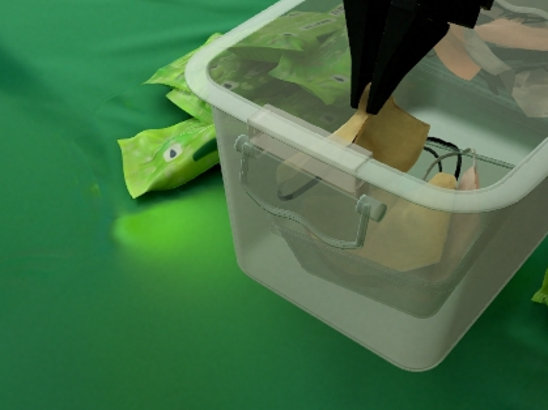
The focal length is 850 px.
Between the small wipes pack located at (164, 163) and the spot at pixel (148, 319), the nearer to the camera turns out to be the spot at pixel (148, 319).
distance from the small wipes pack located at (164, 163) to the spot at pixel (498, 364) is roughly 32 cm
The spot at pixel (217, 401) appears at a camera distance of 58 cm.
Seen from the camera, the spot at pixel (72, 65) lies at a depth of 89 cm.
